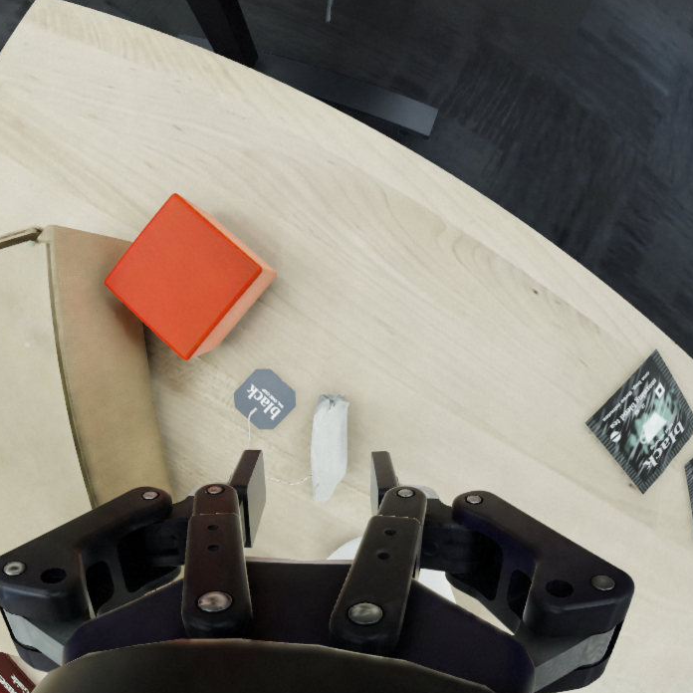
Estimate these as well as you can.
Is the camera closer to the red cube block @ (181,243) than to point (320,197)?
yes
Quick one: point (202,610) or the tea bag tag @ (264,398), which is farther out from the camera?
the tea bag tag @ (264,398)
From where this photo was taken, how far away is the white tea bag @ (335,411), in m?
0.209 meters
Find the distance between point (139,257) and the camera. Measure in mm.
176 millimeters
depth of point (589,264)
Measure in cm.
110.4 centimeters
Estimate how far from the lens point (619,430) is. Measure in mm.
241 millimeters
